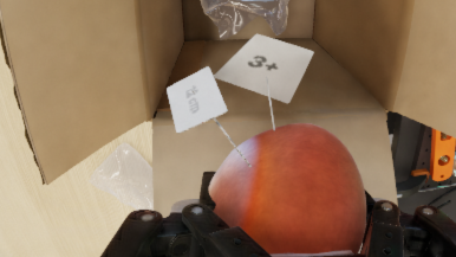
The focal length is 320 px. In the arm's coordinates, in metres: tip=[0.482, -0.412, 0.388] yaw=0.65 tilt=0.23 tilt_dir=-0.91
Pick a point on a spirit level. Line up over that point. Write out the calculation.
Spirit level: at (445, 149)
Spot straight below the gripper: (238, 34)
Offset right in the image ≈ 0.310 m
Offset up in the image ≈ -0.103 m
Image right, in the arm's axes = (cos(yaw), sin(yaw)) = (cos(0.65), sin(0.65)) = (0.796, 0.605)
Image up, in the arm's axes = (-sin(yaw), cos(yaw)) = (-0.605, 0.796)
Move = offset right * image right + offset up * image up = 0.310 * (0.796, 0.605) + (-0.103) * (-0.605, 0.796) = (0.309, 0.106) m
Target = tip + move = (0.482, -0.412) + (0.309, 0.106) = (0.791, -0.306) m
Length of the move = sqrt(0.309^2 + 0.106^2) = 0.327 m
Already lined up (within 0.02 m)? 0.327 >= 0.02, so no
